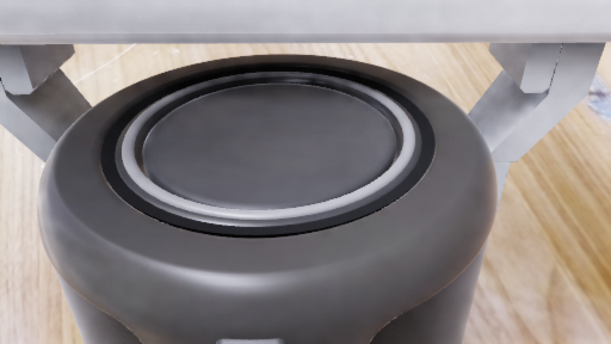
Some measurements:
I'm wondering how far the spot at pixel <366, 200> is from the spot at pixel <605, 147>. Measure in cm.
Best guess: 25.0 centimeters.
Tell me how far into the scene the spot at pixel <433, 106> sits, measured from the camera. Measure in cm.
9.1 centimeters, roughly.
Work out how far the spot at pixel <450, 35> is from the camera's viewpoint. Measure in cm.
About 8.3 centimeters from the camera.
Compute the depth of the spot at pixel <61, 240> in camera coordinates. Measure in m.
Looks like 0.065 meters.
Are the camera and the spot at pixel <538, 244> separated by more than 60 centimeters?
Nope
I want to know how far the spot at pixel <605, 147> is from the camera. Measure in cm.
About 26.5 centimeters.
